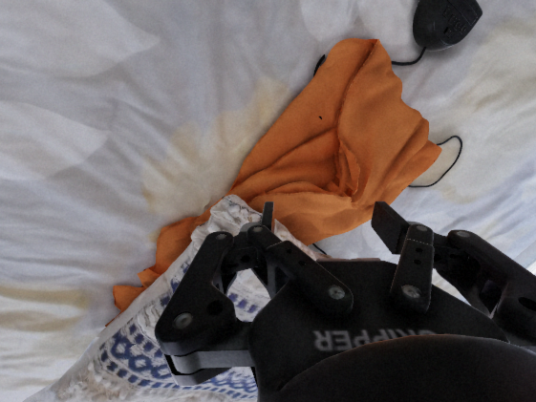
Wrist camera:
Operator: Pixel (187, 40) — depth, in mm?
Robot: approximately 259 millimeters
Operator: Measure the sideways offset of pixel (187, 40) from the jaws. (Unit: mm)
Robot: 146 millimeters to the left
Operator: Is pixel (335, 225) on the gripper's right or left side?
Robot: right
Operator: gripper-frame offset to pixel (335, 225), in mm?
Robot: 65 millimeters to the right, then 129 millimeters down, then 188 millimeters forward
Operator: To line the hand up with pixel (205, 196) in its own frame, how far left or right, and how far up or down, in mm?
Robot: 170 millimeters to the left, then 74 millimeters down
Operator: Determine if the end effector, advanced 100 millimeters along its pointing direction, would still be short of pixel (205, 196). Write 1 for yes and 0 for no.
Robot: 1
